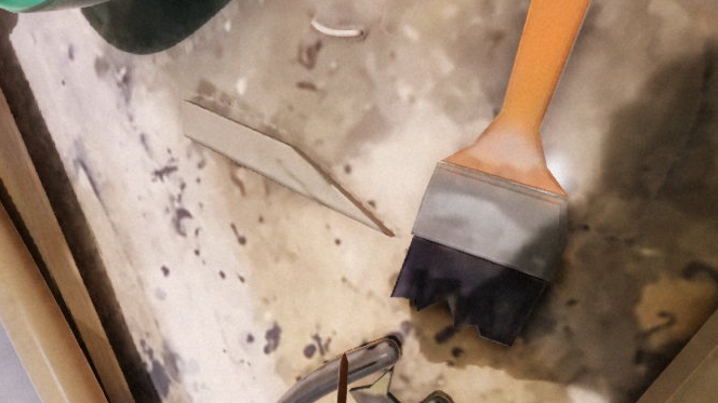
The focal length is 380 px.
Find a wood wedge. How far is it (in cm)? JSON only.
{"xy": [252, 157], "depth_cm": 20.0}
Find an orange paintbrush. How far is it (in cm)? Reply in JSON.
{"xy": [492, 243], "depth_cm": 15.0}
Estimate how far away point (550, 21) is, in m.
0.131
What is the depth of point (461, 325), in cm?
16.8
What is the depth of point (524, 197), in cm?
14.2
